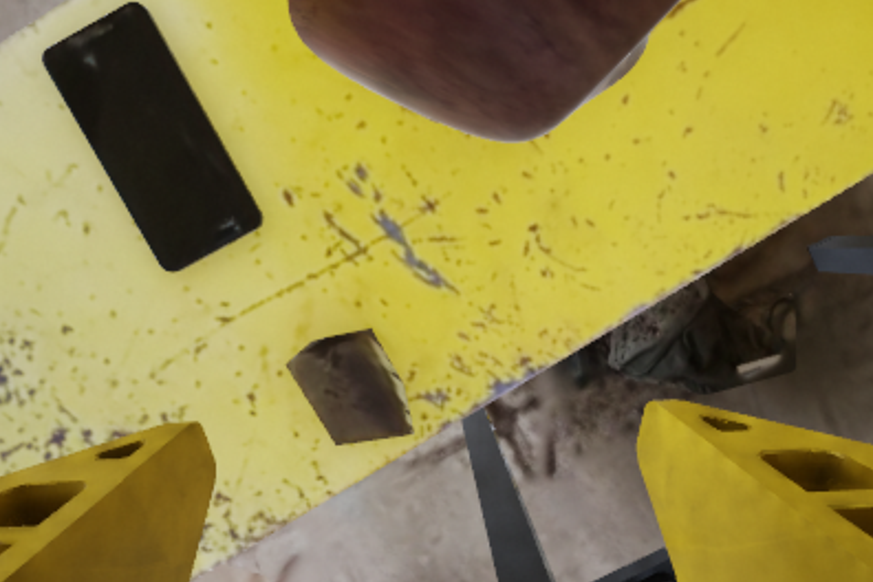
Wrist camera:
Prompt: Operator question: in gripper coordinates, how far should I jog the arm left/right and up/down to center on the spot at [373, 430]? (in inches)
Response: Left by 1.2 in and down by 6.4 in.

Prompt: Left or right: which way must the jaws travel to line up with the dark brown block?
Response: Left.

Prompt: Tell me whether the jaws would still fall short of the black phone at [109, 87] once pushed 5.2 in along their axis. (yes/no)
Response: Yes.

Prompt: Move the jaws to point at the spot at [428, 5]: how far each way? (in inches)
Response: Right by 0.2 in and up by 2.5 in.

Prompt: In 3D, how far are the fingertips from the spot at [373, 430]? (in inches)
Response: About 9.0 in.

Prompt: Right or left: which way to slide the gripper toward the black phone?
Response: Left.

